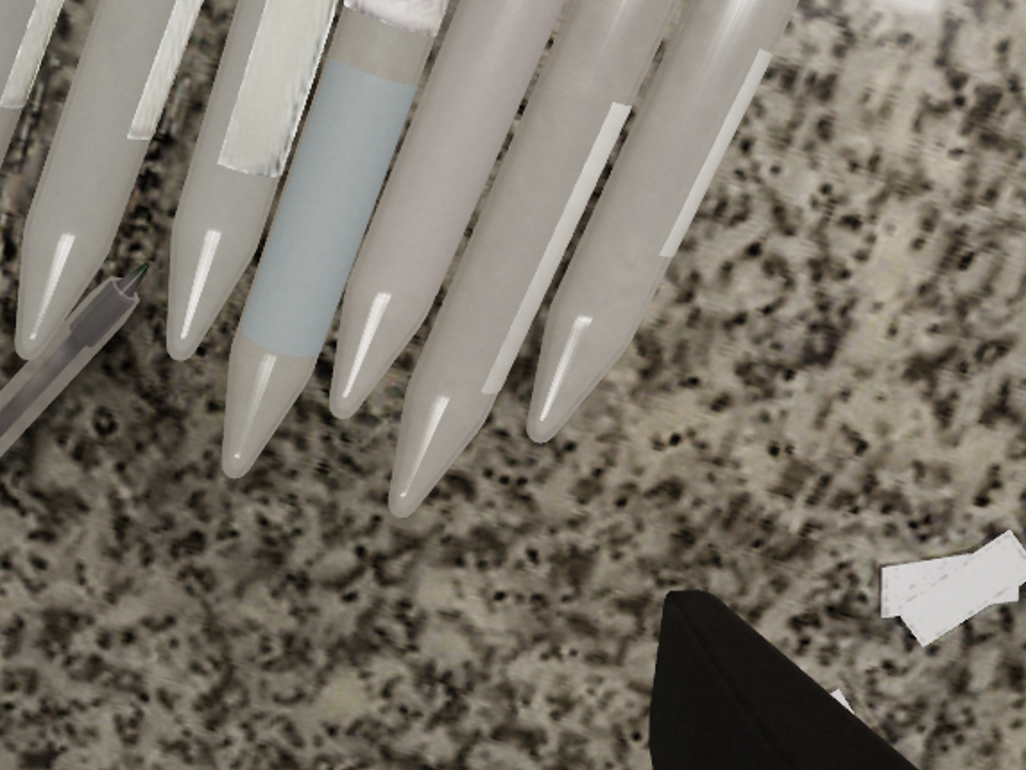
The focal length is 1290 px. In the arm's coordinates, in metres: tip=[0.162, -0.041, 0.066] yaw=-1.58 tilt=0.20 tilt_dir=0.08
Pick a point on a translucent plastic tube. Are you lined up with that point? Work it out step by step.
Translucent plastic tube: at (604, 47)
Spot straight below the gripper: (302, 215)
Error right in the picture ≈ 0.049 m
Error up in the picture ≈ 0.027 m
Picture right, in the arm's axes = (cos(yaw), sin(yaw)) = (cos(-1.58), sin(-1.58)) = (-0.009, -1.000)
Picture up, in the arm's axes = (-sin(yaw), cos(yaw)) = (1.000, -0.009)
Move = error right × picture right + error up × picture up = 0.049 × (-0.009, -1.000) + 0.027 × (1.000, -0.009) = (0.027, -0.049) m
Goal = tip + move = (0.162, -0.041) + (0.027, -0.049) = (0.189, -0.090) m
Length of the move = √(0.027² + (-0.049)²) = 0.056 m
Lined up (within 0.02 m)? 0.056 ≥ 0.02, so no
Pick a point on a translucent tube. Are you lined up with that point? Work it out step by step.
Translucent tube: at (473, 86)
Spot straight below the gripper: (302, 215)
Error right in the picture ≈ 0.028 m
Error up in the picture ≈ 0.021 m
Picture right, in the arm's axes = (cos(yaw), sin(yaw)) = (cos(-1.58), sin(-1.58)) = (-0.009, -1.000)
Picture up, in the arm's axes = (-sin(yaw), cos(yaw)) = (1.000, -0.009)
Move = error right × picture right + error up × picture up = 0.028 × (-0.009, -1.000) + 0.021 × (1.000, -0.009) = (0.021, -0.028) m
Goal = tip + move = (0.162, -0.041) + (0.021, -0.028) = (0.183, -0.069) m
Length of the move = √(0.021² + (-0.028)²) = 0.035 m
Lined up (within 0.02 m)? 0.035 ≥ 0.02, so no
